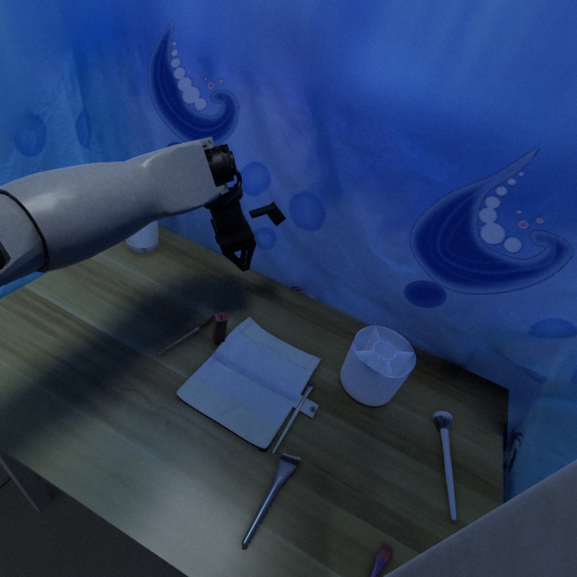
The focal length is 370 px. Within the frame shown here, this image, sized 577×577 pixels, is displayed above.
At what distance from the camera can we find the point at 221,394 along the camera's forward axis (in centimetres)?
67.7

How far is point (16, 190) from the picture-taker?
0.370 meters

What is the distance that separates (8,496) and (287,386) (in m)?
1.029

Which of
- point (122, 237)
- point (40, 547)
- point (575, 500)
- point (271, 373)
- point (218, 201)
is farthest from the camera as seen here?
point (40, 547)

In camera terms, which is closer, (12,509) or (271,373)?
(271,373)

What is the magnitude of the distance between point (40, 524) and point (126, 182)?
45.77 inches

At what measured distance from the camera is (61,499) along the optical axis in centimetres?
113.6

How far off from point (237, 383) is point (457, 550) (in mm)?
640

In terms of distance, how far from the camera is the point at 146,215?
48.0 centimetres

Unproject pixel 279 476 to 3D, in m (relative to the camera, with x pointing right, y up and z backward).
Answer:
(-0.014, -0.297, -0.584)

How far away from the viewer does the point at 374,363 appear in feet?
2.288

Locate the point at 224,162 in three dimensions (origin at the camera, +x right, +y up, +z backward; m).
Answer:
(-0.105, 0.205, -0.602)

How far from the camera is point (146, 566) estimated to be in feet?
3.475

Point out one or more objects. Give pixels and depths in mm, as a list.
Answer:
- white brush wrap (249,390): 696 mm
- white round brush holder (370,375): 666 mm
- large white handled brush (442,421): 703 mm
- silver flat top brush (290,460): 609 mm

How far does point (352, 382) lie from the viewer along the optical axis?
708 mm

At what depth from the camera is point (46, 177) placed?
392mm

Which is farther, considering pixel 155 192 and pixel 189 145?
pixel 189 145

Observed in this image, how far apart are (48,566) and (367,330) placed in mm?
1099
